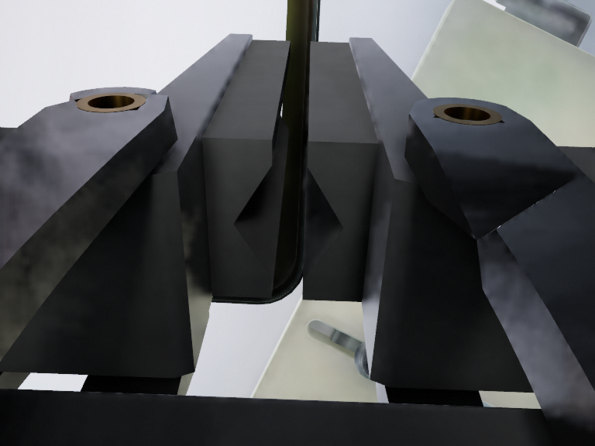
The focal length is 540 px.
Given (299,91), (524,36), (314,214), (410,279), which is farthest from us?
(524,36)

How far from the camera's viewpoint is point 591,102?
6.97 inches

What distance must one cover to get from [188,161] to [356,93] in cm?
3.2

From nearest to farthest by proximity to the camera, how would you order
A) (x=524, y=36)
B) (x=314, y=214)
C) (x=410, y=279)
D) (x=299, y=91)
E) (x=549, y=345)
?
(x=549, y=345)
(x=410, y=279)
(x=314, y=214)
(x=299, y=91)
(x=524, y=36)

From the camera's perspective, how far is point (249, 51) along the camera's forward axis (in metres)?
0.097

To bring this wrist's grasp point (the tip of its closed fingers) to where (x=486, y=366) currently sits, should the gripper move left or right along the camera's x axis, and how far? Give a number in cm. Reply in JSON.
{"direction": "right", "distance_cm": 1.9}

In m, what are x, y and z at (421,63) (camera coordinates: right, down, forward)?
(0.041, -0.052, 0.178)

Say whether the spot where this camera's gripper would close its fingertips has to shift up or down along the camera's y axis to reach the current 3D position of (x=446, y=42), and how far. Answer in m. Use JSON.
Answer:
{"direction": "up", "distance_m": 0.034}

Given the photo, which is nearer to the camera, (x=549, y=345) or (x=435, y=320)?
(x=549, y=345)

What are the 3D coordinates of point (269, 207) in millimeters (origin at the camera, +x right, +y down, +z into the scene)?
(-4, -2, 79)

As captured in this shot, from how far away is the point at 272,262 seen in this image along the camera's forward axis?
0.229 feet

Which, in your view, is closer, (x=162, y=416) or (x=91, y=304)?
(x=162, y=416)

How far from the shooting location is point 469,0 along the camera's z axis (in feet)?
0.578

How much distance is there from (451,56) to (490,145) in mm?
149

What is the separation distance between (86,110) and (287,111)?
0.072 metres

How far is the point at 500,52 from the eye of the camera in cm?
17.7

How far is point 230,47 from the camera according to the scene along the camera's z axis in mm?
95

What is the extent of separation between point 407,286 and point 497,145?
16 mm

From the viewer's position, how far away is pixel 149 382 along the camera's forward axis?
59 millimetres

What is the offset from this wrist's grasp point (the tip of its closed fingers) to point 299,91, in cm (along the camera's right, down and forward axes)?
(0.0, -0.2, 0.5)

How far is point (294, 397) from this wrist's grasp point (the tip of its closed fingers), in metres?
0.115

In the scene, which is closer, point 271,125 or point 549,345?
point 549,345

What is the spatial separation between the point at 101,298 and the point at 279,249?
0.215 ft

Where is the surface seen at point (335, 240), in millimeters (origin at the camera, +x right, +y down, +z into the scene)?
(4, 2, 64)

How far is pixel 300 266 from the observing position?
112 millimetres

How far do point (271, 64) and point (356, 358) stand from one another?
122 millimetres

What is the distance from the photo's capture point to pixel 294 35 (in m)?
0.114
